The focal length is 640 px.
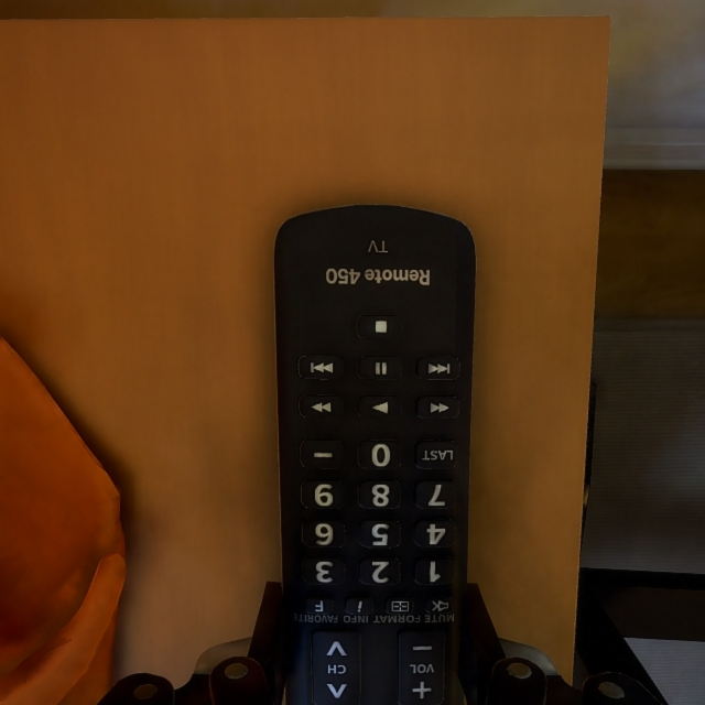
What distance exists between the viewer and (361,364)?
0.523ft

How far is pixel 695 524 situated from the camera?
1021 mm

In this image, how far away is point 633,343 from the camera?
0.97 metres

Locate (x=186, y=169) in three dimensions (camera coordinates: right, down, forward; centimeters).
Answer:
(-4.6, -5.1, 18.0)

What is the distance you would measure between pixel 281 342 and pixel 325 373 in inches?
0.54

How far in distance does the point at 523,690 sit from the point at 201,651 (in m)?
0.11

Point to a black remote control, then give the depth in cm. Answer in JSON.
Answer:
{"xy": [376, 610], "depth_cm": 17.3}

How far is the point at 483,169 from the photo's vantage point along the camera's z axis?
182mm

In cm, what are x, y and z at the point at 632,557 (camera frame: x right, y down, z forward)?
(44.7, 32.8, 102.8)

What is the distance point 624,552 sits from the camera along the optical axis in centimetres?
102.6

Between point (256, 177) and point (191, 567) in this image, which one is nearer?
point (256, 177)

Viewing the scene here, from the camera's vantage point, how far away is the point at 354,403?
162 mm

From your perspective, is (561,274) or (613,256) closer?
(561,274)

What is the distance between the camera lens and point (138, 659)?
0.676ft

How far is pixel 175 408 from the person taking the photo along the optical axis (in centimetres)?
19.2

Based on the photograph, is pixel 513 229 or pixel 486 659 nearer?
pixel 486 659

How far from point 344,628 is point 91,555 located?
3.03 inches

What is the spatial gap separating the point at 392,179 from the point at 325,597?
0.12 metres
